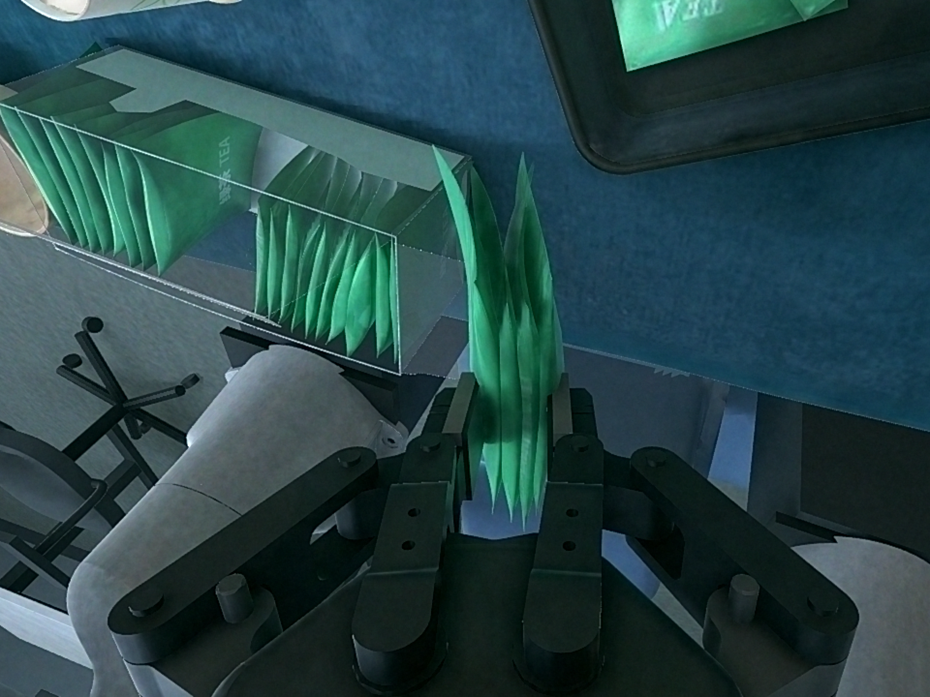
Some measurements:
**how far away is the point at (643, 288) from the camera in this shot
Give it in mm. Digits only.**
372

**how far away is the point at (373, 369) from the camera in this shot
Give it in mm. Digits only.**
518

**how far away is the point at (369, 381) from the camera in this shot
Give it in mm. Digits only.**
518

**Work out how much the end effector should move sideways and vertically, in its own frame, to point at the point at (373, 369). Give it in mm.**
left: 143, down: 143

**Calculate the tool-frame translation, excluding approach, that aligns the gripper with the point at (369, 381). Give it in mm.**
left: 147, down: 152

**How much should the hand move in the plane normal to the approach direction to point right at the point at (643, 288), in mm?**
right: 68, down: 30

